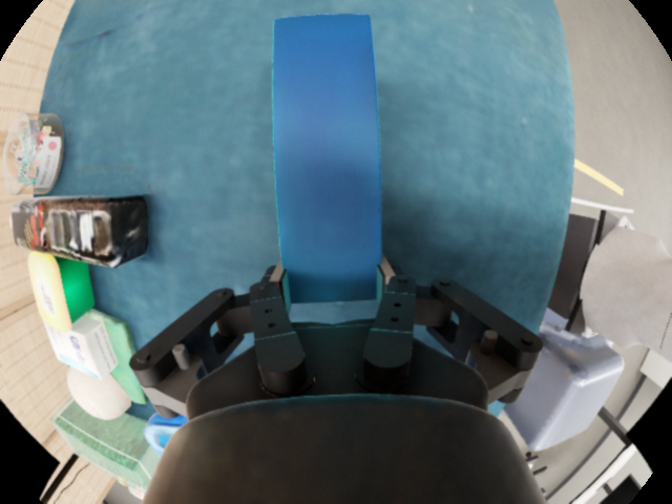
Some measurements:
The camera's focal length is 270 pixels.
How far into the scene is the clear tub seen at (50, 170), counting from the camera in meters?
about 0.177 m
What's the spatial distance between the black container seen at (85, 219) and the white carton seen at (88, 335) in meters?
about 0.148 m
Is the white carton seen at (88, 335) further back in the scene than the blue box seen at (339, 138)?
yes
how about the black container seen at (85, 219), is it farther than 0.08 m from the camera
yes
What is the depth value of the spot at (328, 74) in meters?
about 0.112 m
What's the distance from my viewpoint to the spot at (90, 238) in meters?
about 0.158 m
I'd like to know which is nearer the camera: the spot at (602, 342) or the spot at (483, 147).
the spot at (483, 147)
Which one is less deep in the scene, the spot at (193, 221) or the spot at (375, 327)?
the spot at (375, 327)
